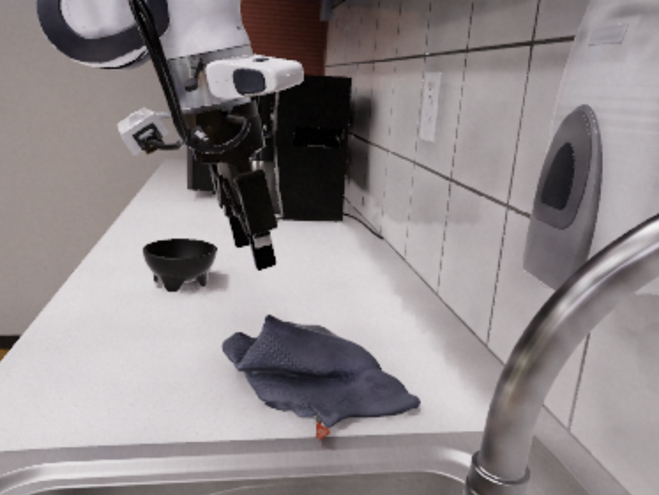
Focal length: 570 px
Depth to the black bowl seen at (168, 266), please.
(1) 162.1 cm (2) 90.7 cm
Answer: (2) 90.7 cm
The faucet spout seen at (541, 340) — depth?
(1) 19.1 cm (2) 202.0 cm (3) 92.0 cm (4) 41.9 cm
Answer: (1) 19.1 cm
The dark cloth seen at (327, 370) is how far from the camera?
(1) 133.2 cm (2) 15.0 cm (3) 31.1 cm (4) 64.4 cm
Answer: (4) 64.4 cm
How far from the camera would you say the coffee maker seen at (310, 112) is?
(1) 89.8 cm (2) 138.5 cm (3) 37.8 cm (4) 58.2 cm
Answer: (2) 138.5 cm
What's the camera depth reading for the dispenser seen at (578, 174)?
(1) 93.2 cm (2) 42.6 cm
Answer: (2) 42.6 cm
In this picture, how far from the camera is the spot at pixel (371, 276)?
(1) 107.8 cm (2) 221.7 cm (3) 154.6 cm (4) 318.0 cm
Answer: (1) 107.8 cm
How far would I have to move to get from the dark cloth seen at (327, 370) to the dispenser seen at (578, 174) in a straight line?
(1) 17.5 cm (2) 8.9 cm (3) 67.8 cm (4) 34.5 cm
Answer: (4) 34.5 cm
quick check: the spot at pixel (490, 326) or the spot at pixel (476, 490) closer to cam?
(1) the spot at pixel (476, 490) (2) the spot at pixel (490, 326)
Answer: (1) the spot at pixel (476, 490)
